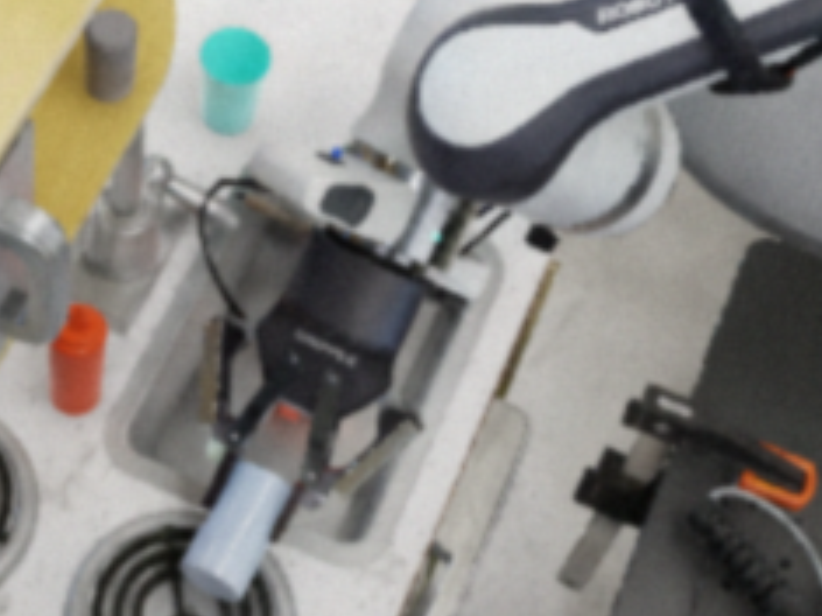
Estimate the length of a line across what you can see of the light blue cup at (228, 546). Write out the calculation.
True size ≈ 7.5 cm
Edge pixels: (204, 591), (270, 472)
Size in the image = √((270 − 204)² + (591 − 472)²) = 136 px
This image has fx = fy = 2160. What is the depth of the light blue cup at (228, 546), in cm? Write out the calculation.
Depth = focal length × true size / size in the image = 2160 × 7.5 / 136 = 119.1 cm
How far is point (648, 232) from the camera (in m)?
2.107
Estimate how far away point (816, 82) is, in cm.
163.8
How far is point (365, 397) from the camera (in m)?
1.213
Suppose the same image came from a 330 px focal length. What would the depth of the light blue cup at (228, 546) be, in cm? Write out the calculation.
Depth = focal length × true size / size in the image = 330 × 7.5 / 136 = 18.2 cm
